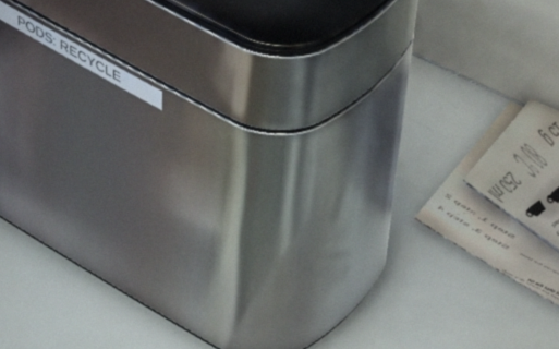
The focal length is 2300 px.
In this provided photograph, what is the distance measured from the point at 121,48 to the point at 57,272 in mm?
176

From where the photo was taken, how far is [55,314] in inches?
47.19

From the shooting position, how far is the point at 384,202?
3.868 ft

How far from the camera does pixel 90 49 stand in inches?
43.58

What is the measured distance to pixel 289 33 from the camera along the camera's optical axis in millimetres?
1038

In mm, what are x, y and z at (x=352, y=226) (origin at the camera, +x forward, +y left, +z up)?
(1152, -37, -26)

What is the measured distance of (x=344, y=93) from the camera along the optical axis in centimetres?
107.2

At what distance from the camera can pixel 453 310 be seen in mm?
1216

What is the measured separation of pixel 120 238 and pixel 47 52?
0.111 meters

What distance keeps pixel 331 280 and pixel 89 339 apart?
130mm

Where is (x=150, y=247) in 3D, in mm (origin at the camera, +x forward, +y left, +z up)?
(1170, 65, -37)

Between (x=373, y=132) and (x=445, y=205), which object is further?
(x=445, y=205)

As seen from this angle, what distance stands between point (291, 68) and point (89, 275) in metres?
0.232

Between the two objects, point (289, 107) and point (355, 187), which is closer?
point (289, 107)

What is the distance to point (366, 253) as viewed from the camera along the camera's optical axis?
1.187m

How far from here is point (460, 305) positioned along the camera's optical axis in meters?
1.218
